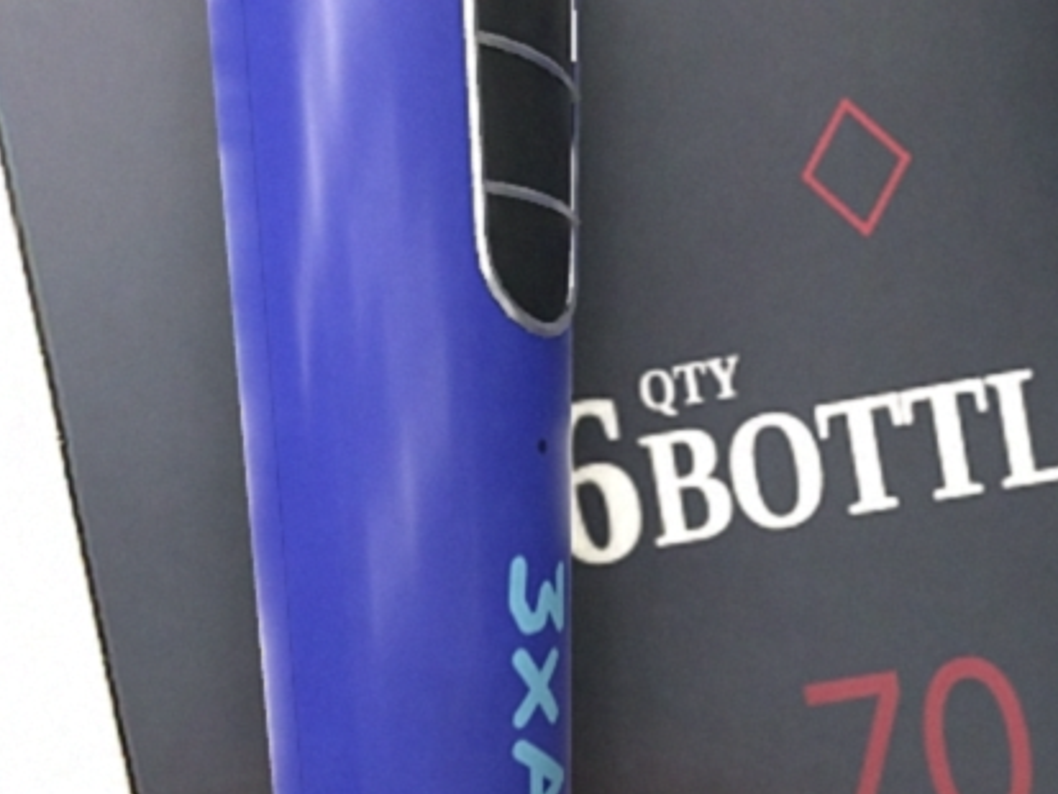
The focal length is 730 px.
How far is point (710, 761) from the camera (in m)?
0.103
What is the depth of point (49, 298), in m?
0.105
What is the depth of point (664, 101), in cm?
10.2
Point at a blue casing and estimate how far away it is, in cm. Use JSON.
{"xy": [416, 201], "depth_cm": 6.4}
